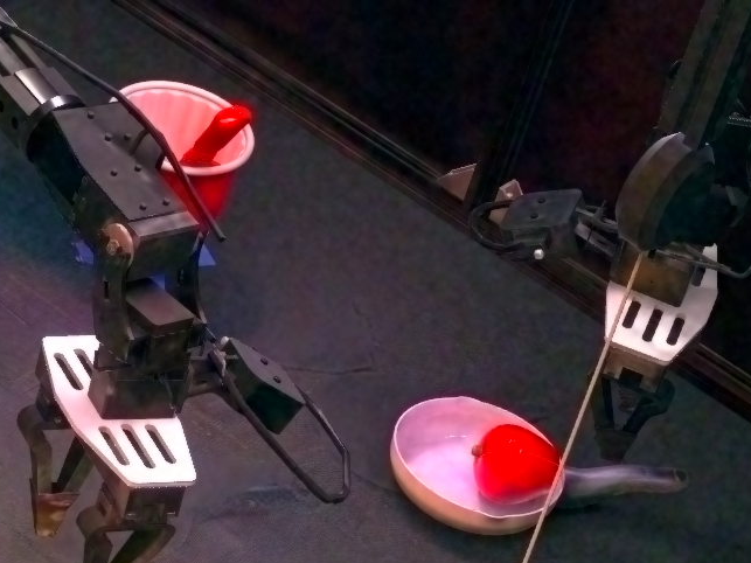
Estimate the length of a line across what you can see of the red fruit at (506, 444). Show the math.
Real size ≈ 4.8 cm
Edges: (477, 444), (551, 445)
Size in pixels = sqrt((551 - 477)^2 + (445 - 444)^2) = 74 px
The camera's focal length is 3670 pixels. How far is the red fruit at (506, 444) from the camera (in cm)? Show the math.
Distance = focal length * real size / size in pixels = 3670 * 4.8 / 74 = 238.1 cm
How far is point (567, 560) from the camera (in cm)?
239.0
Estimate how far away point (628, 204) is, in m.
1.460
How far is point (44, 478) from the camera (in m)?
2.187
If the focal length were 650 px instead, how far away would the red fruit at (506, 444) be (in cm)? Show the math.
Distance = focal length * real size / size in pixels = 650 * 4.8 / 74 = 42.2 cm
